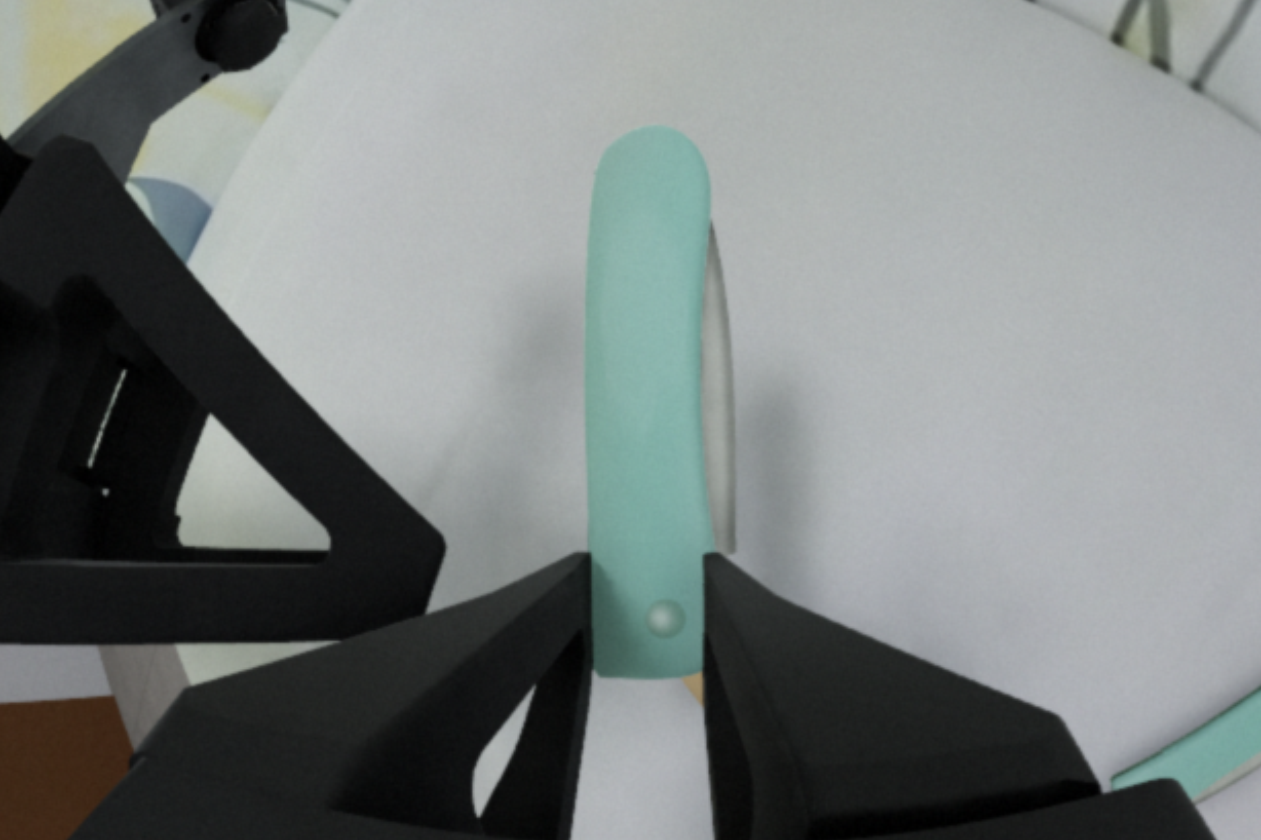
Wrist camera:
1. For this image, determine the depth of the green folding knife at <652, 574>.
about 102mm
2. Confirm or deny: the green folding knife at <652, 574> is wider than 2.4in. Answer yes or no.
no
